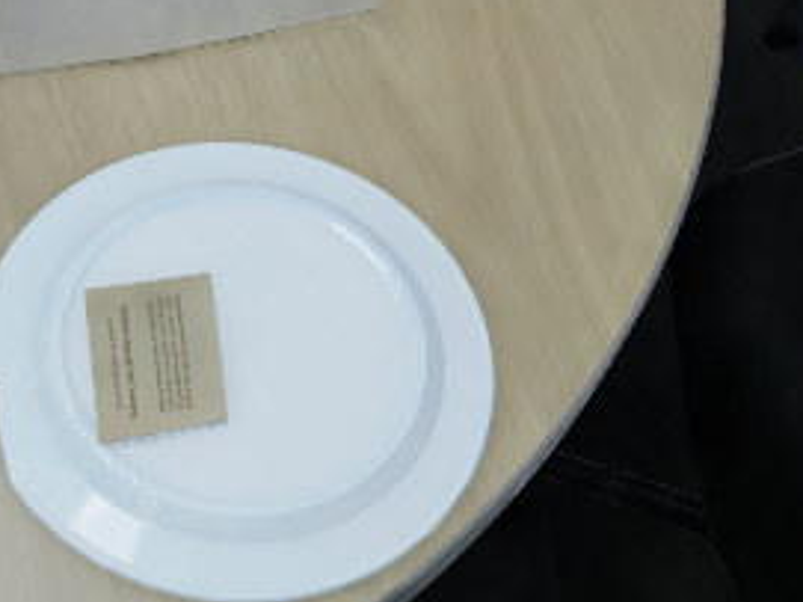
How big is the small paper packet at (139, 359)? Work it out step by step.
Physical size ~ 4.5 cm
Edges: (92, 365), (218, 350)
Size in the image = sqrt((218 - 92)**2 + (365 - 350)**2) = 127 px
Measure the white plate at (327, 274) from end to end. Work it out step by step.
Physical size ~ 18.4 cm
Edges: (2, 450), (473, 293)
Size in the image = sqrt((473 - 2)**2 + (450 - 293)**2) = 496 px
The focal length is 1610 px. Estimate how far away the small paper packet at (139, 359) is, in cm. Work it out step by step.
Depth = focal length * physical size / size in the image = 1610 * 4.5 / 127 = 57.0 cm
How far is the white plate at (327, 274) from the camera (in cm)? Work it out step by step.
Depth = focal length * physical size / size in the image = 1610 * 18.4 / 496 = 59.7 cm
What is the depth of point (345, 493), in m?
0.55
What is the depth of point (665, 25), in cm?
68.4
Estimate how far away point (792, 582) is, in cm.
87.6
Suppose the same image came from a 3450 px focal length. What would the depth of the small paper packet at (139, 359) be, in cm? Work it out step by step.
Depth = focal length * physical size / size in the image = 3450 * 4.5 / 127 = 122.2 cm
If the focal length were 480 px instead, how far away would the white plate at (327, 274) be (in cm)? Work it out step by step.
Depth = focal length * physical size / size in the image = 480 * 18.4 / 496 = 17.8 cm
